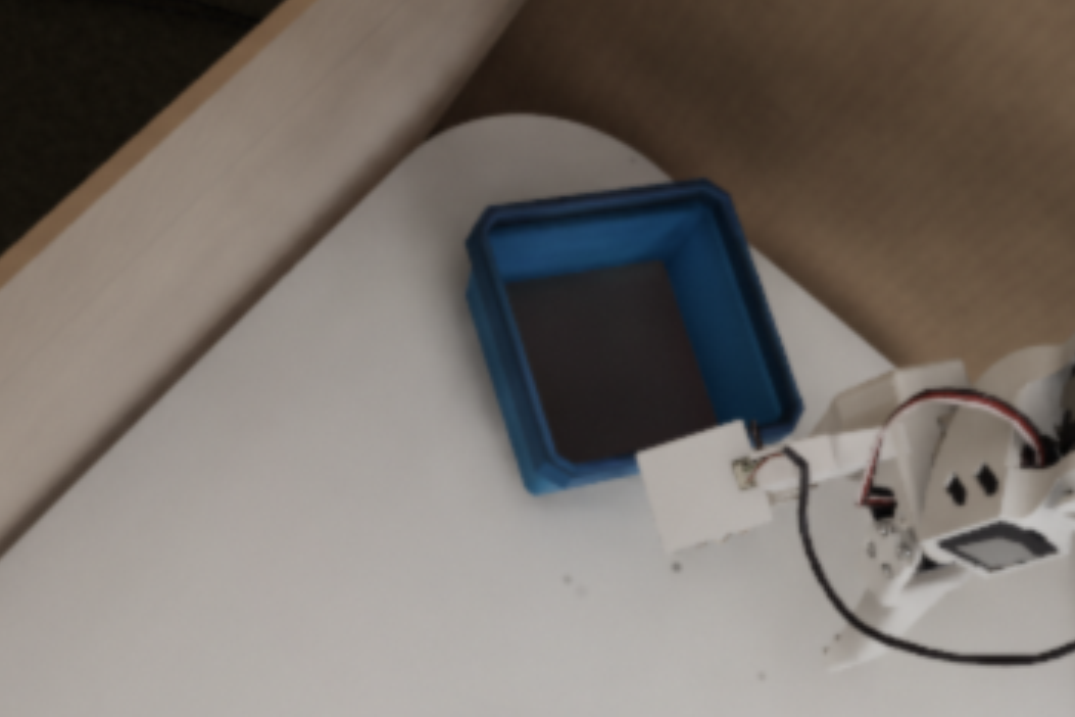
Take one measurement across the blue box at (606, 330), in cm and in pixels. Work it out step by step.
Real size ≈ 11.5 cm
Endpoints: (484, 358), (765, 294)
Apparent size = √((765 − 484)² + (358 − 294)²) = 288 px
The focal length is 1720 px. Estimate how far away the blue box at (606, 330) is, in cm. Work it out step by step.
Depth = focal length × real size / apparent size = 1720 × 11.5 / 288 = 68.7 cm
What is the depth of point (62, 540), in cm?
60.8
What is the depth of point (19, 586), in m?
0.60
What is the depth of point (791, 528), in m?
0.73
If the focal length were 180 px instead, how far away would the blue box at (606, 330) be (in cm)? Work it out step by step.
Depth = focal length × real size / apparent size = 180 × 11.5 / 288 = 7.2 cm
